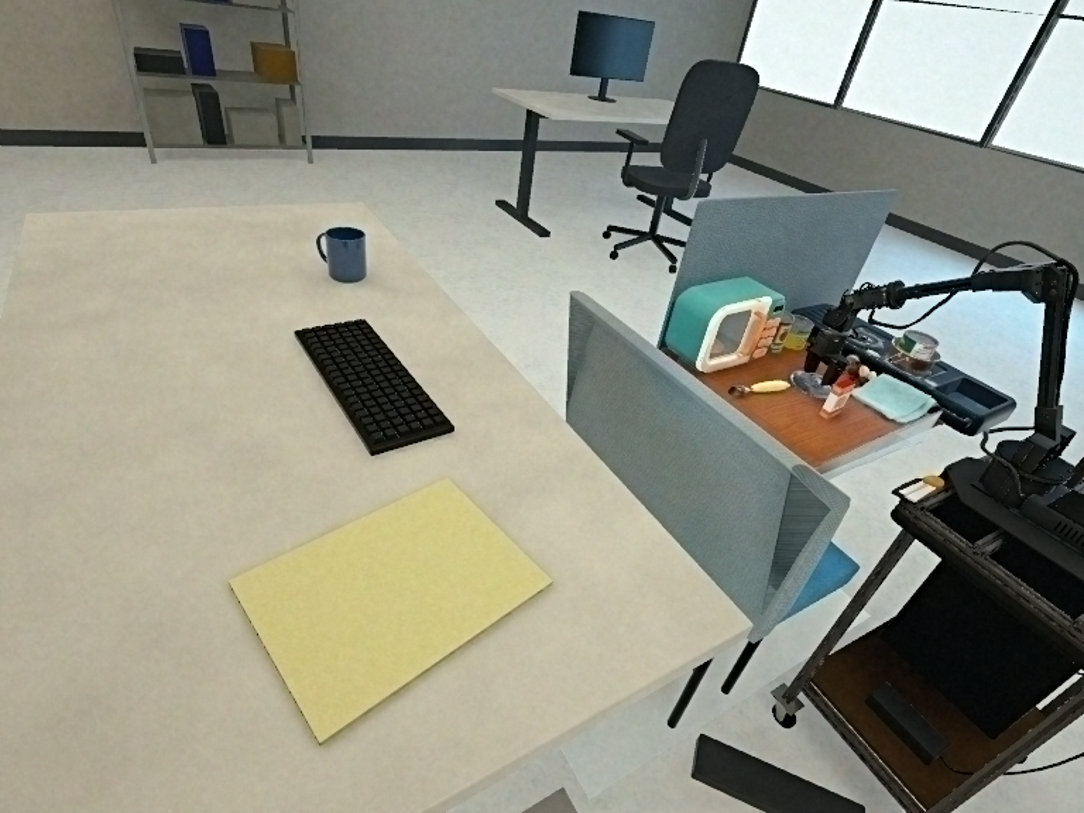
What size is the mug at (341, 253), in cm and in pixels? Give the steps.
Real size ≈ 11.9 cm
Opposite edges: (341, 227), (341, 281)
Apparent size = 281 - 227 = 54 px
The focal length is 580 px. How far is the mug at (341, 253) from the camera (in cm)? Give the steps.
Distance from the camera = focal length × real size / apparent size = 580 × 11.9 / 54 = 127.8 cm
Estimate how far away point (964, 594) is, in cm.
116.0
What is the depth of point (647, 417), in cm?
109.8
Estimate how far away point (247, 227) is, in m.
1.394
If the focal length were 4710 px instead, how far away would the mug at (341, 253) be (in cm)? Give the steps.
Distance from the camera = focal length × real size / apparent size = 4710 × 11.9 / 54 = 1037.9 cm
